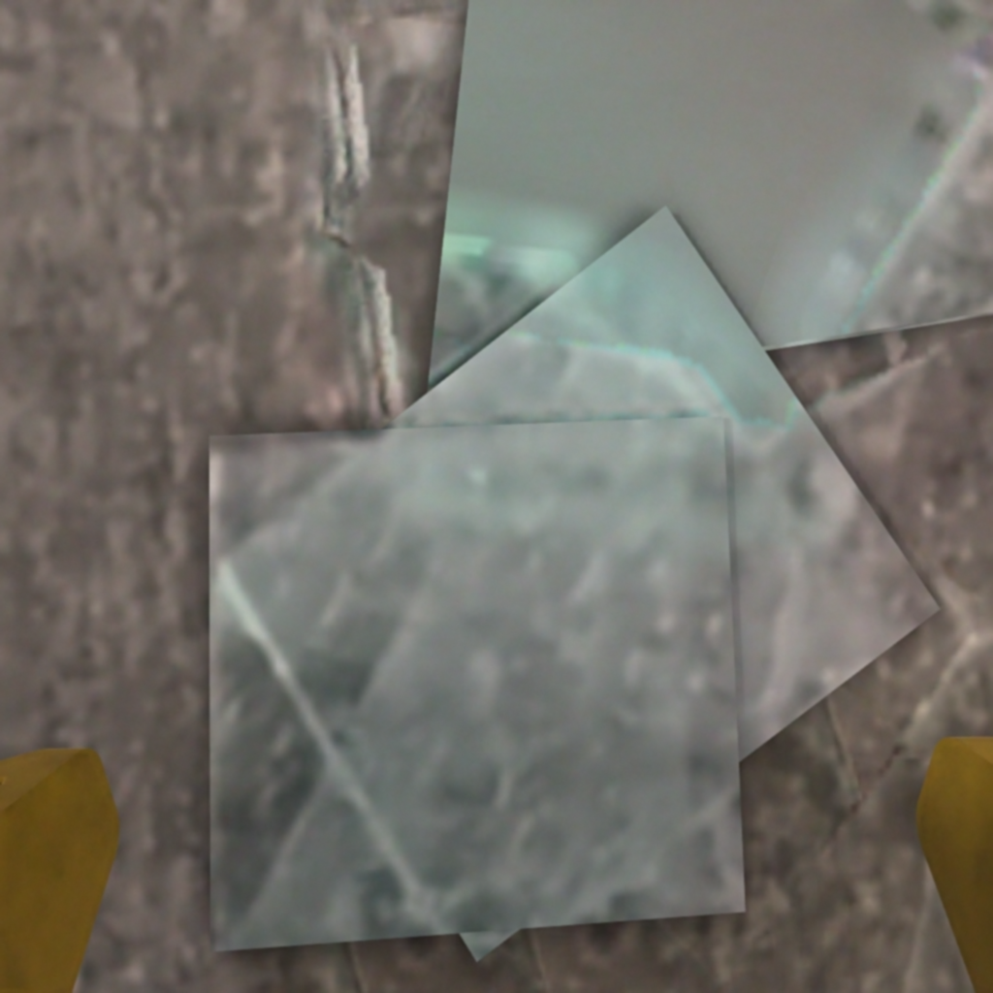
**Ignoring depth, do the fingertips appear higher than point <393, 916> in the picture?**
yep

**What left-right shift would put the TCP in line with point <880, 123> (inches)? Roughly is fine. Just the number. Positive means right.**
+2

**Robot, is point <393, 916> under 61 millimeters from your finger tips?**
yep

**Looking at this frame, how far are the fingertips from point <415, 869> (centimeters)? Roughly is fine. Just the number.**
3

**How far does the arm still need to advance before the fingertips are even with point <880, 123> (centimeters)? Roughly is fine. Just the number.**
7

